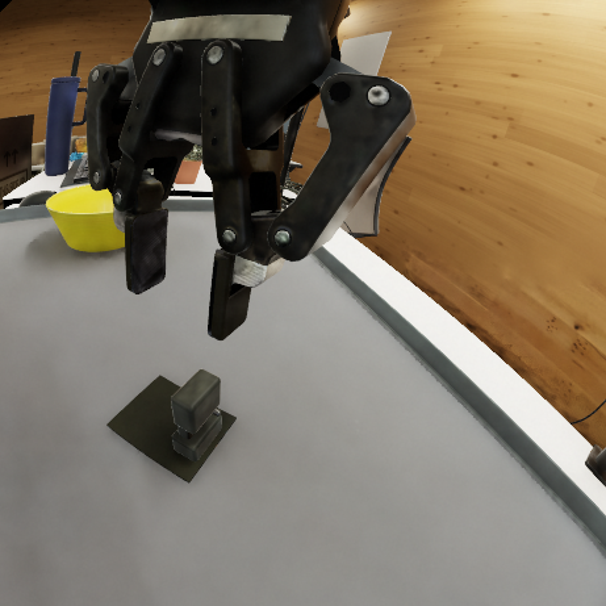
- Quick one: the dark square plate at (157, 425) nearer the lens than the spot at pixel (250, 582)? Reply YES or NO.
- NO
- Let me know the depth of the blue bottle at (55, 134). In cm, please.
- 59.2 centimetres
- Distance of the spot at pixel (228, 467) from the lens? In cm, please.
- 17.6 centimetres
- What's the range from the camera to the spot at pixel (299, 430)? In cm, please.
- 21.3 centimetres
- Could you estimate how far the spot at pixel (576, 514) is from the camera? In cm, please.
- 15.2 centimetres
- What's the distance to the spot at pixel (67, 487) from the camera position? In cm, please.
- 13.1 centimetres
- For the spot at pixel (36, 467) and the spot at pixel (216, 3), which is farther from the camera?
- The spot at pixel (36, 467)
